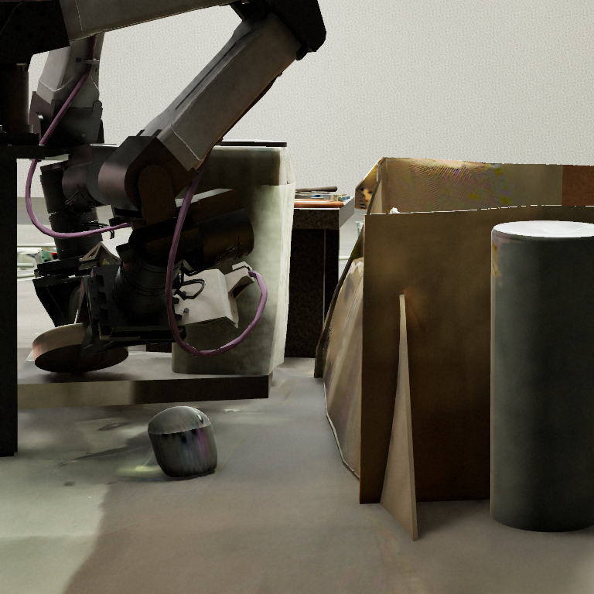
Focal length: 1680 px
I'm trying to tell which is farther from the camera, point column 387, row 441 or point column 237, row 348.

point column 237, row 348

Determine whether the orange handled scissors at column 322, row 203 is positioned at a distance of less than 1 m from the camera. Reply YES or NO.

NO

distance from camera to point column 380, row 289? Report lengths in metres.

1.43

closest to cam between point column 376, row 180 and point column 518, row 506?

point column 518, row 506

